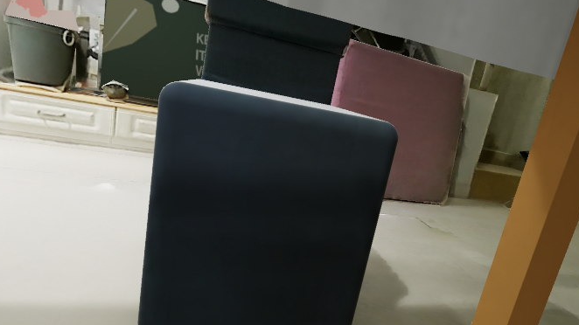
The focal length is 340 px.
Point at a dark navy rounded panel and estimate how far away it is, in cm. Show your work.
Location: (273, 265)
Endpoints: (153, 157), (388, 180)
Apparent size = sqrt((388 - 153)^2 + (180 - 157)^2) = 236 px
Actual size: about 38.7 cm
Distance = focal length * actual size / apparent size = 340 * 38.7 / 236 = 55.8 cm
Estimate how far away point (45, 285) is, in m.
0.67
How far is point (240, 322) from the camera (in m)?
0.62
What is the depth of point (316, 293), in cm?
64.2
